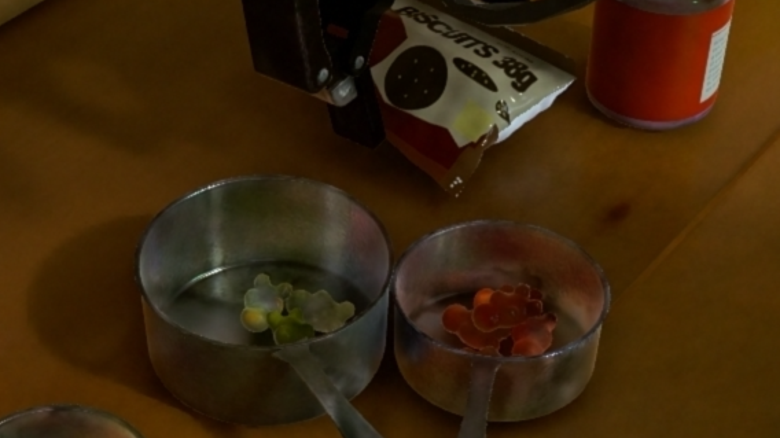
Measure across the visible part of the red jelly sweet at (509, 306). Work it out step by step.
True size ≈ 2.3 cm
Endpoints: (472, 317), (538, 299)
Size in the image = sqrt((538 - 472)^2 + (317 - 299)^2) = 68 px
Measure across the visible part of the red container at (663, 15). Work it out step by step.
True size ≈ 5.2 cm
Endpoints: (594, 4), (728, 27)
Size in the image = sqrt((728 - 594)^2 + (27 - 4)^2) = 136 px
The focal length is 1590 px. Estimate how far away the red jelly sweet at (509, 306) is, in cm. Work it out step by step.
Depth = focal length * true size / size in the image = 1590 * 2.3 / 68 = 53.8 cm
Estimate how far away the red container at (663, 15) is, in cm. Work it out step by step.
Depth = focal length * true size / size in the image = 1590 * 5.2 / 136 = 60.8 cm
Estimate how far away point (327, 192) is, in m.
0.548
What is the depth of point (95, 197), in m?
0.608
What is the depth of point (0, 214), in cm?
60.0
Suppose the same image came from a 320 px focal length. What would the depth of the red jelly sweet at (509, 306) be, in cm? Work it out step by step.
Depth = focal length * true size / size in the image = 320 * 2.3 / 68 = 10.8 cm
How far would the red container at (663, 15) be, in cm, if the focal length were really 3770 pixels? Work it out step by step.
Depth = focal length * true size / size in the image = 3770 * 5.2 / 136 = 144.1 cm
